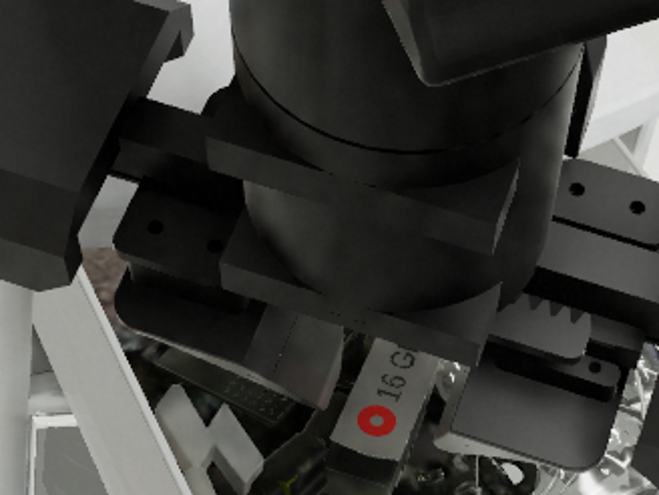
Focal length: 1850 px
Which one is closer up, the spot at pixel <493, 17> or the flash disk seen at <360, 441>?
The spot at pixel <493, 17>.

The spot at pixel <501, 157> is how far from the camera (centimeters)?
Roughly 29 centimeters.

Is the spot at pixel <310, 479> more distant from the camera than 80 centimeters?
No.

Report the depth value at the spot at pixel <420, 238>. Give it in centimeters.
Roughly 30 centimeters.

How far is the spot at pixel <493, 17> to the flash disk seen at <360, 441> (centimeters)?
Roughly 22 centimeters.

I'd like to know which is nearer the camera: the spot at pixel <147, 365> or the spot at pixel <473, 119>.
The spot at pixel <473, 119>.

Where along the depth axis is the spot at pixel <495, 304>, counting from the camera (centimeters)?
Roughly 33 centimeters.

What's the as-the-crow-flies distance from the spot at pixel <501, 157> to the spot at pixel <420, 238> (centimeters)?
Roughly 2 centimeters.

